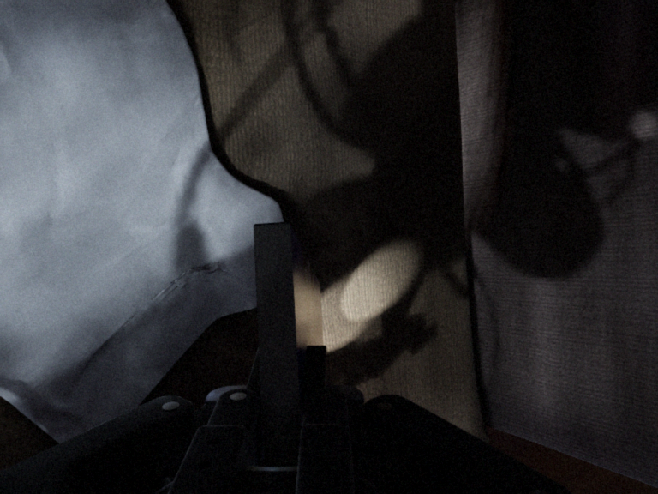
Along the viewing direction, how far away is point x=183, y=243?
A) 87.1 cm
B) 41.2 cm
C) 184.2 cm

B

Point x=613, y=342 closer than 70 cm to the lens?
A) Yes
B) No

A

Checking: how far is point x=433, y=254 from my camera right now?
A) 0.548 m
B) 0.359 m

A

